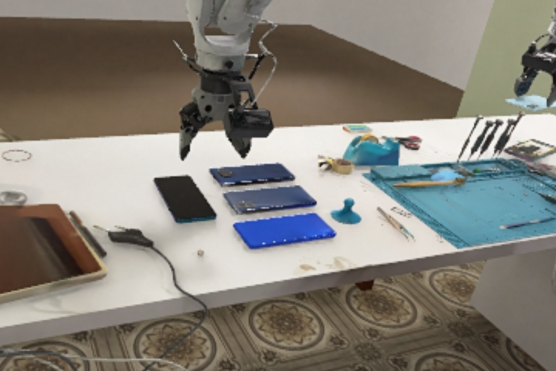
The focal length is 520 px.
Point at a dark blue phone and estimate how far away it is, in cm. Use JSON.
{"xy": [283, 203], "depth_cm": 95.6}
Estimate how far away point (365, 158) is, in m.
1.152
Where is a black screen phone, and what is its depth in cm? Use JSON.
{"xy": [189, 203], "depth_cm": 93.0}
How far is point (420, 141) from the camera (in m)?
1.319
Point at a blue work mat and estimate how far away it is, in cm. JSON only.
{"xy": [462, 212], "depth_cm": 100.8}
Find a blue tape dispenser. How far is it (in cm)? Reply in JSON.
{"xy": [368, 155], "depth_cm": 115.1}
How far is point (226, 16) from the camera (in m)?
0.719
